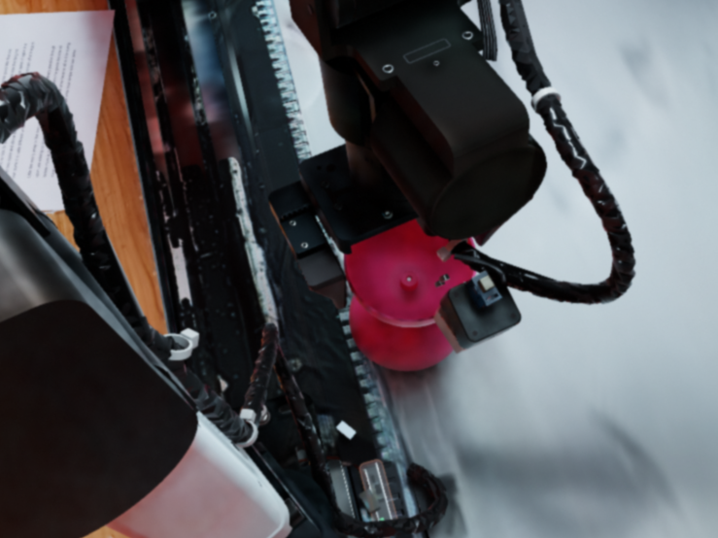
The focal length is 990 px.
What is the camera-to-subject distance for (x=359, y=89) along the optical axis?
47.2cm

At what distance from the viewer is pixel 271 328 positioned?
1.772 ft

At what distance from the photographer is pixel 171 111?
828 mm

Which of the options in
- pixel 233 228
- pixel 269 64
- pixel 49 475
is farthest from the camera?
pixel 269 64

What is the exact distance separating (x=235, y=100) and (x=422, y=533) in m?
0.391

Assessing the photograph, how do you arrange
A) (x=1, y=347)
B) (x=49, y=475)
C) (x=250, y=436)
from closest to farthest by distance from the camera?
(x=1, y=347) → (x=49, y=475) → (x=250, y=436)

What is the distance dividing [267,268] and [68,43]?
293mm

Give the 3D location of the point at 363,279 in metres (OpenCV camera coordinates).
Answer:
(0.003, 0.007, 0.648)

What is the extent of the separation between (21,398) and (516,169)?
27.2cm

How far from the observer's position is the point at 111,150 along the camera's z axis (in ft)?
2.647

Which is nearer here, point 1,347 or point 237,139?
point 1,347

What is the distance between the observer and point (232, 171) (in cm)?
79.3

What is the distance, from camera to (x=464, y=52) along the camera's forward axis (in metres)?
0.437

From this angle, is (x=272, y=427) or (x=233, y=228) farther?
(x=233, y=228)

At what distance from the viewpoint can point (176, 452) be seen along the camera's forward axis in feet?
0.972

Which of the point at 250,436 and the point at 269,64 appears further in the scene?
the point at 269,64

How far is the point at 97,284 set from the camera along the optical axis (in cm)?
29.9

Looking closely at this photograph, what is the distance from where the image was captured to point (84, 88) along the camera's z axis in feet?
2.743

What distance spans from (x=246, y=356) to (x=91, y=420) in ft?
1.527

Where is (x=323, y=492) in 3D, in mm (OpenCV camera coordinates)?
(-21, 131, 581)

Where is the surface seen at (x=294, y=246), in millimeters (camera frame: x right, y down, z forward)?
(-37, -13, 564)

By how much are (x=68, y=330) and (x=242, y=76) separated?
0.650 meters

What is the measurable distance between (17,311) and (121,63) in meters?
0.731
